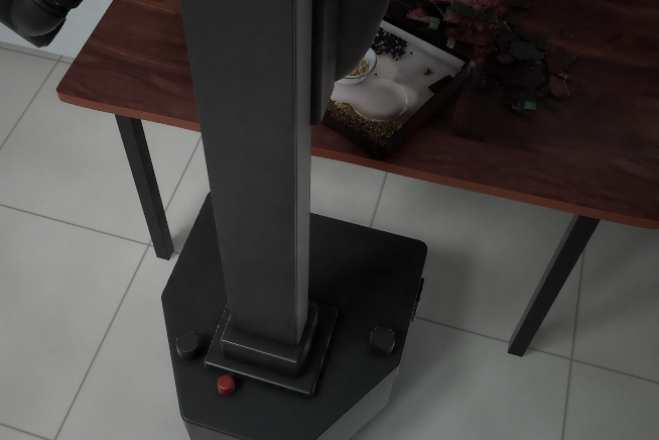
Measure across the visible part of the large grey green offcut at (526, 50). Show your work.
Actual size ≈ 6.3 cm
Opposite edges: (509, 50), (539, 50)
Size in pixels = 539 - 509 = 30 px
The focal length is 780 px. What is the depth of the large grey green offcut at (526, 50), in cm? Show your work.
Depth = focal length · actual size / size in pixels = 780 · 6.3 / 30 = 163.8 cm
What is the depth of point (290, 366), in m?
1.649
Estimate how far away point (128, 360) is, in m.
2.064
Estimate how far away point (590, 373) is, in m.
2.012
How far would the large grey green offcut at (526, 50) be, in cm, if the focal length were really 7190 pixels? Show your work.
Depth = focal length · actual size / size in pixels = 7190 · 6.3 / 30 = 1509.9 cm
